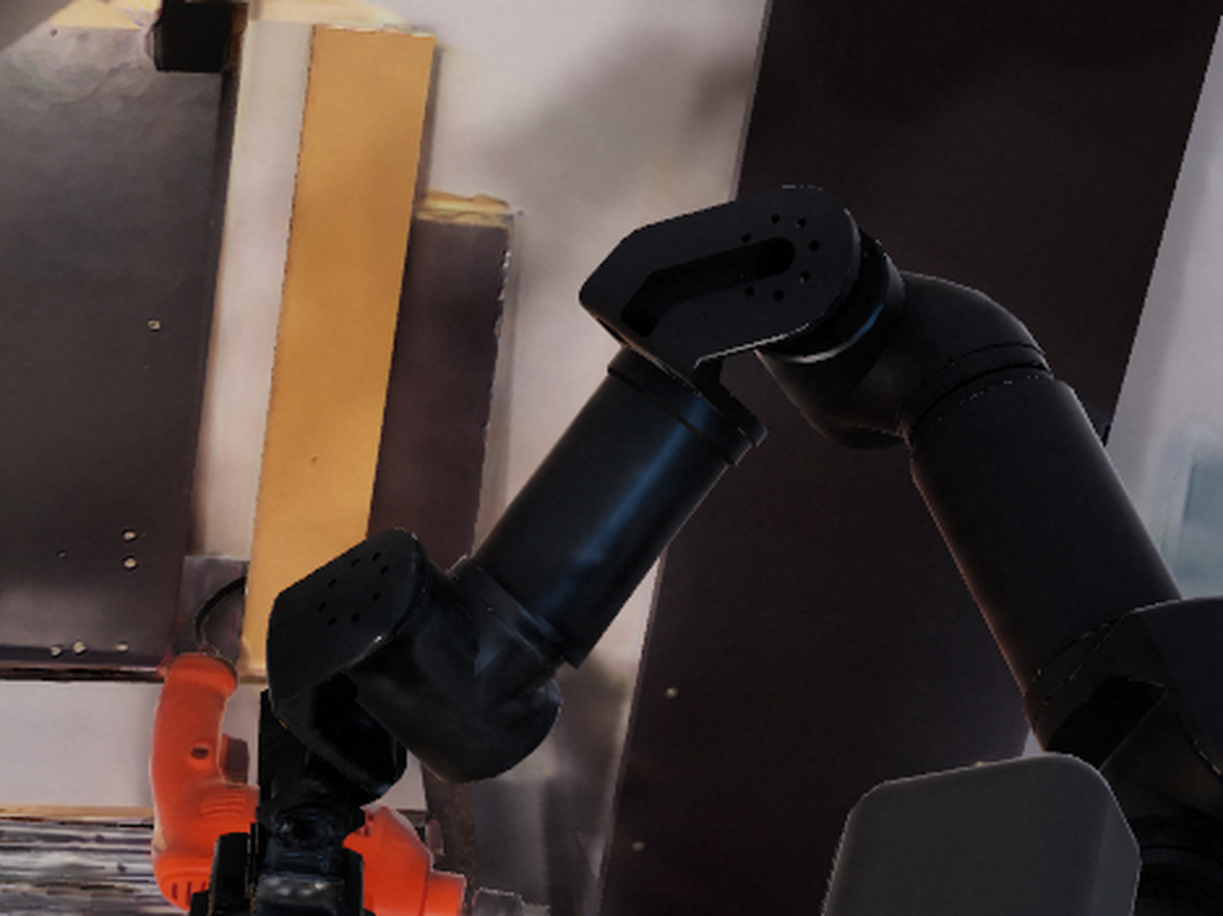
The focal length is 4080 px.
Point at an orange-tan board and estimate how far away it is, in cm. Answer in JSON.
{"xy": [366, 181], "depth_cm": 231.4}
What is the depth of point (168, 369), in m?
2.367
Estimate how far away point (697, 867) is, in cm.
259.4
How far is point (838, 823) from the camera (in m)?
2.580
